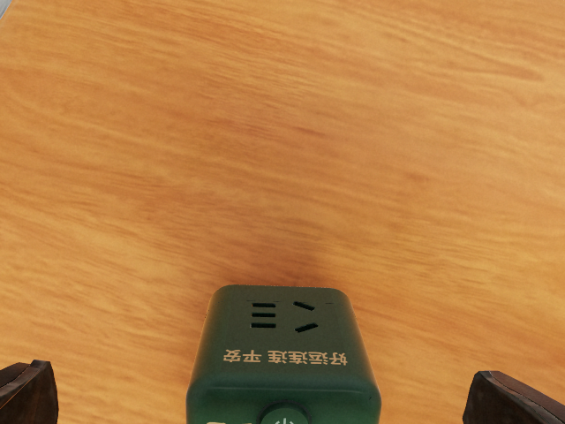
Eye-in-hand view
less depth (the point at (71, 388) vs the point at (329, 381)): The point at (329, 381).
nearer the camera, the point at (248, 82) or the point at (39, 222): The point at (39, 222).
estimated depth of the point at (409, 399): 0.20 metres.
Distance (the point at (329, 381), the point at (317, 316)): 0.03 metres.
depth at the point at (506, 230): 0.23 metres.
